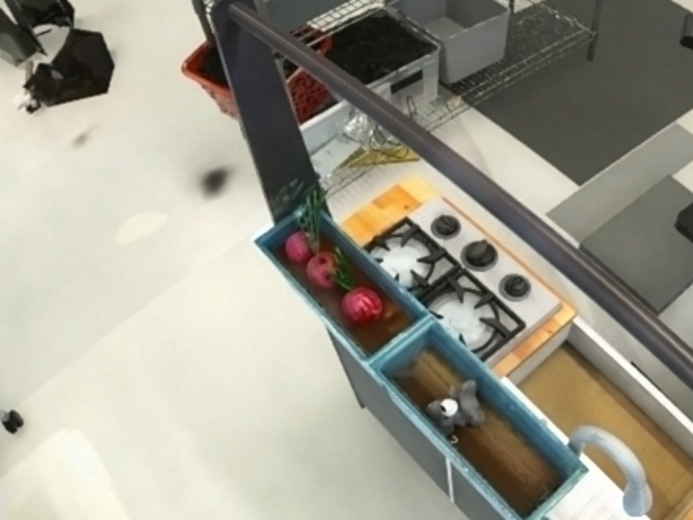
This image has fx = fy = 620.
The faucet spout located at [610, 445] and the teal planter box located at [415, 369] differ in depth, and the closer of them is the faucet spout.
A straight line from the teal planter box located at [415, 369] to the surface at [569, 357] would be 33.3cm long.
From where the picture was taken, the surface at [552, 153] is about 185.3cm away.
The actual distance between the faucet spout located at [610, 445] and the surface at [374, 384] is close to 58.5cm.
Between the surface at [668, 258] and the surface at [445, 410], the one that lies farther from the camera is the surface at [668, 258].
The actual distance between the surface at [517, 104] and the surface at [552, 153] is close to 25.3cm.
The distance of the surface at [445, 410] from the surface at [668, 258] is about 115.2cm.
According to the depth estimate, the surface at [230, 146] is 211.7cm from the camera.
